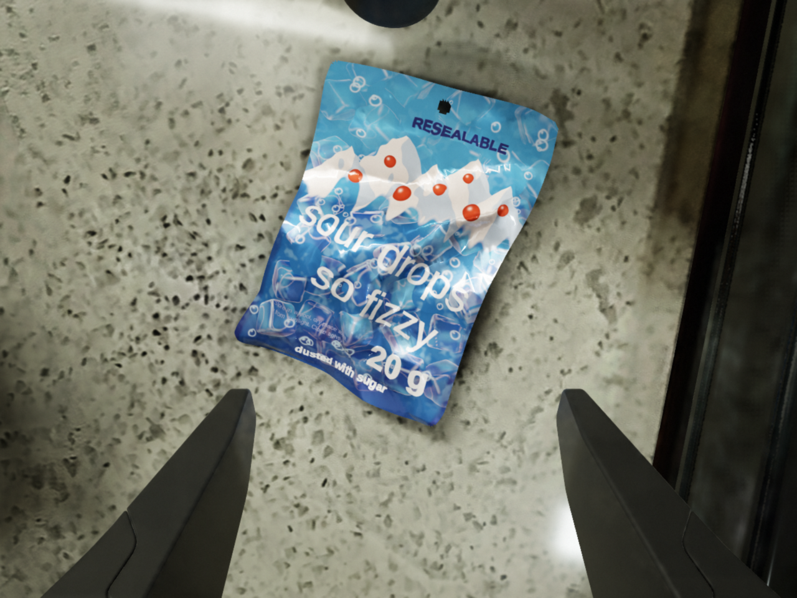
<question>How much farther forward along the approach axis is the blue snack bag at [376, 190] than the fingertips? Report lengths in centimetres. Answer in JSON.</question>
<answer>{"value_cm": 11}</answer>
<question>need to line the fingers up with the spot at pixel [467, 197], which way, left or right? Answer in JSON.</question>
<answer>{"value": "right"}</answer>
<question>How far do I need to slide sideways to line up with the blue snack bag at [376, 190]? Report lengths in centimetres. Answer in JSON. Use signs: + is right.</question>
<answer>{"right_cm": -1}</answer>
